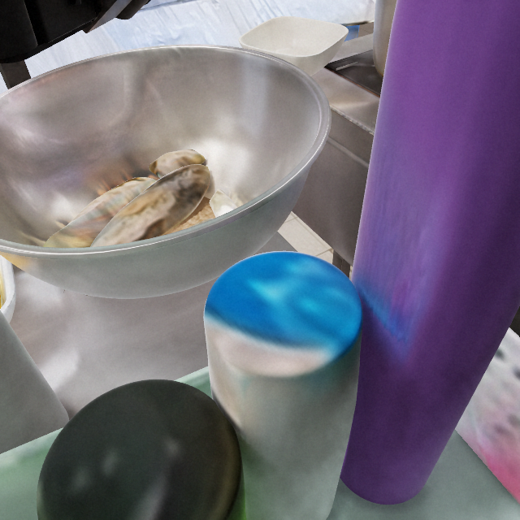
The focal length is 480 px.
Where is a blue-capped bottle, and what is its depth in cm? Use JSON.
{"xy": [307, 369], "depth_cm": 14.7}
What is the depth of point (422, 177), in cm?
12.7
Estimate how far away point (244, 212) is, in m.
0.277
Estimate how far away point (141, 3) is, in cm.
69.6
